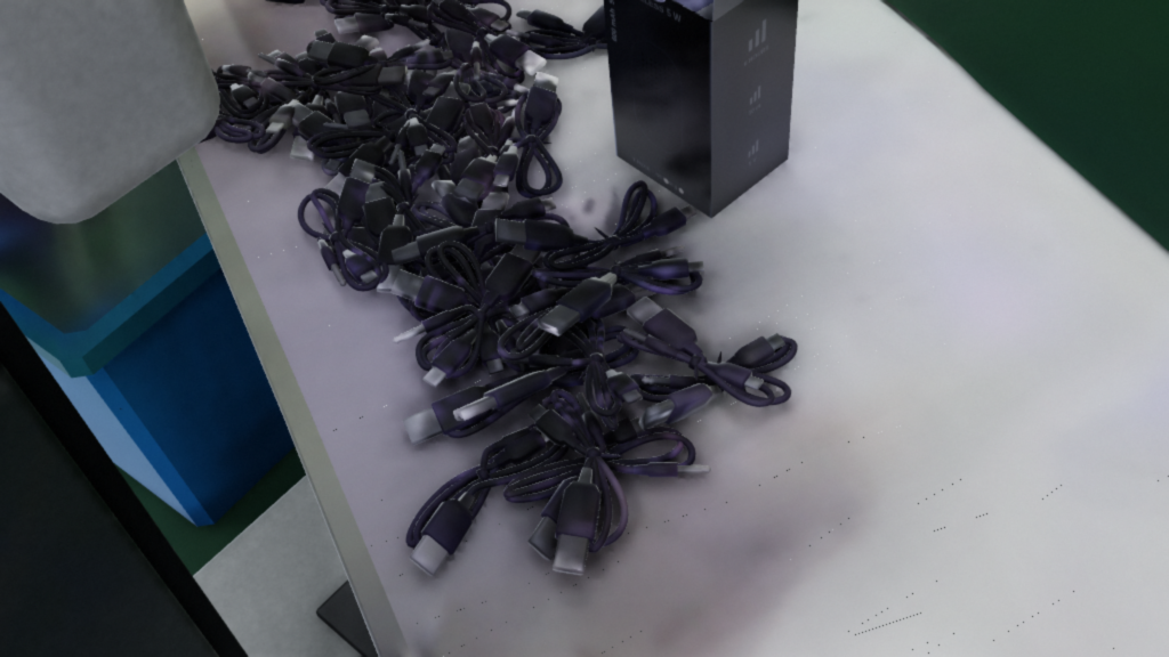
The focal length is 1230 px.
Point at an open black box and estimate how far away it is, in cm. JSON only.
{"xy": [700, 135], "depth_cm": 56.0}
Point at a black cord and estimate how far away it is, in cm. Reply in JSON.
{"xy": [674, 342], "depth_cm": 53.4}
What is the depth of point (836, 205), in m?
0.59
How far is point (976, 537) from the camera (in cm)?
47.8
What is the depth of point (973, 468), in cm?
49.7
